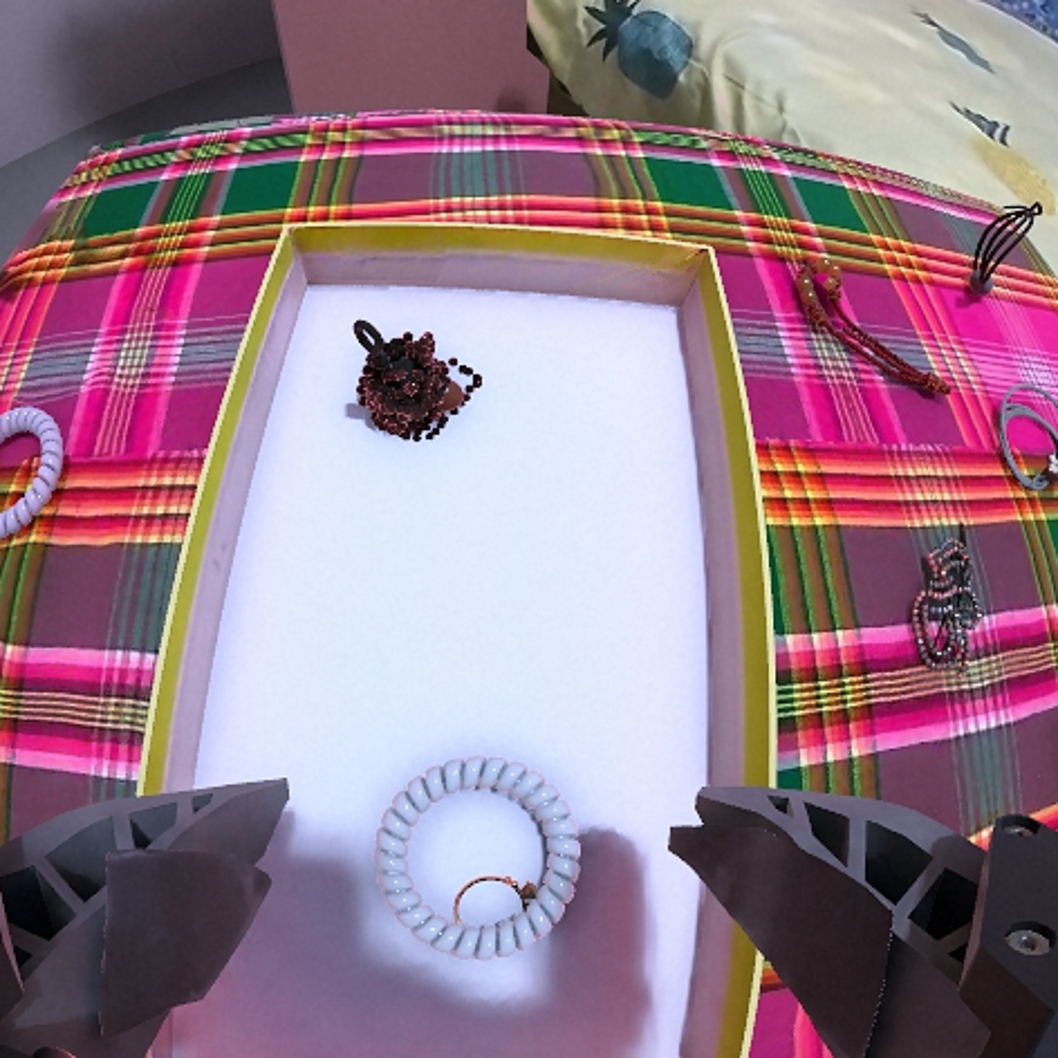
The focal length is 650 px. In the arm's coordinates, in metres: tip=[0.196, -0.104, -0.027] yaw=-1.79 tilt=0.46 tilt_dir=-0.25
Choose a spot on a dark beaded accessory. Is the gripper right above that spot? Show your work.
Dark beaded accessory: at (391, 377)
Where the gripper would land: (480, 820)
Error right in the image ~ -0.028 m
Error up in the image ~ 0.129 m
Image right, in the arm's axes = (cos(yaw), sin(yaw)) = (cos(-1.79), sin(-1.79)) = (-0.217, -0.976)
Image up, in the arm's axes = (-sin(yaw), cos(yaw)) = (0.976, -0.217)
Move = error right * image right + error up * image up = -0.028 * (-0.217, -0.976) + 0.129 * (0.976, -0.217) = (0.132, -0.001) m
Target = tip + move = (0.196, -0.104) + (0.132, -0.001) = (0.328, -0.105) m
Distance to move = sqrt(0.132**2 + (-0.001)**2) = 0.132 m
Lined up (within 0.02 m)? 0.132 >= 0.02, so no
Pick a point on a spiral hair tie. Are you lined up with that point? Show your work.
Spiral hair tie: at (545, 794)
Where the gripper would land: (480, 820)
Error right in the image ~ 0.017 m
Error up in the image ~ 0.007 m
Image right, in the arm's axes = (cos(yaw), sin(yaw)) = (cos(-1.79), sin(-1.79)) = (-0.217, -0.976)
Image up, in the arm's axes = (-sin(yaw), cos(yaw)) = (0.976, -0.217)
Move = error right * image right + error up * image up = 0.017 * (-0.217, -0.976) + 0.007 * (0.976, -0.217) = (0.003, -0.018) m
Target = tip + move = (0.196, -0.104) + (0.003, -0.018) = (0.199, -0.122) m
Distance to move = sqrt(0.003**2 + (-0.018)**2) = 0.018 m
Lined up (within 0.02 m)? 0.018 < 0.02, so yes
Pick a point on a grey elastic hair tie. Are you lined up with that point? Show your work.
Grey elastic hair tie: at (1050, 476)
Where the gripper would land: (480, 820)
Error right in the image ~ 0.250 m
Error up in the image ~ 0.110 m
Image right, in the arm's axes = (cos(yaw), sin(yaw)) = (cos(-1.79), sin(-1.79)) = (-0.217, -0.976)
Image up, in the arm's axes = (-sin(yaw), cos(yaw)) = (0.976, -0.217)
Move = error right * image right + error up * image up = 0.250 * (-0.217, -0.976) + 0.110 * (0.976, -0.217) = (0.053, -0.268) m
Target = tip + move = (0.196, -0.104) + (0.053, -0.268) = (0.249, -0.372) m
Distance to move = sqrt(0.053**2 + (-0.268)**2) = 0.273 m
Lined up (within 0.02 m)? 0.273 >= 0.02, so no
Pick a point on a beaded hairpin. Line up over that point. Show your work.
Beaded hairpin: at (953, 581)
Where the gripper would land: (480, 820)
Error right in the image ~ 0.174 m
Error up in the image ~ 0.066 m
Image right, in the arm's axes = (cos(yaw), sin(yaw)) = (cos(-1.79), sin(-1.79)) = (-0.217, -0.976)
Image up, in the arm's axes = (-sin(yaw), cos(yaw)) = (0.976, -0.217)
Move = error right * image right + error up * image up = 0.174 * (-0.217, -0.976) + 0.066 * (0.976, -0.217) = (0.027, -0.184) m
Target = tip + move = (0.196, -0.104) + (0.027, -0.184) = (0.223, -0.288) m
Distance to move = sqrt(0.027**2 + (-0.184)**2) = 0.186 m
Already lined up (within 0.02 m)? 0.186 >= 0.02, so no
